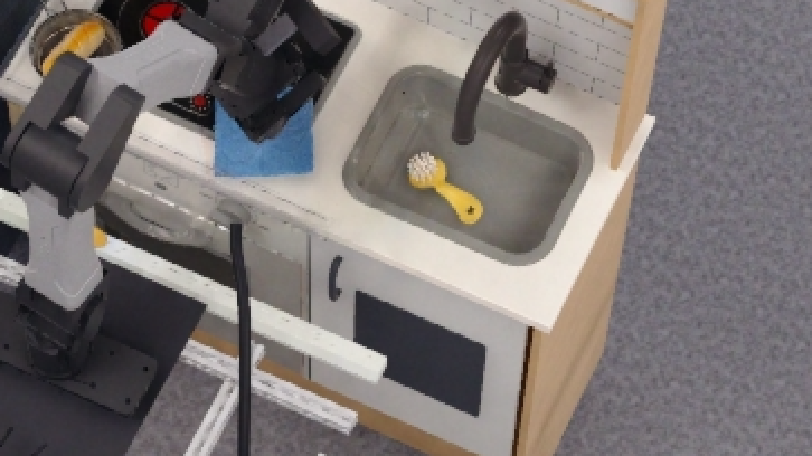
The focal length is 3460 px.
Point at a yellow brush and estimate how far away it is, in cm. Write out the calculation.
Location: (430, 166)
Opposite edges: (409, 160), (480, 212)
Size in the image = √((480 - 409)² + (212 - 160)²) = 88 px
True size ≈ 9.7 cm
Distance = focal length · true size / size in the image = 3460 · 9.7 / 88 = 381.4 cm
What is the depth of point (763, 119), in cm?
452.1
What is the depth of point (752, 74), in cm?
455.0
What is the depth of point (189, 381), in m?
4.300
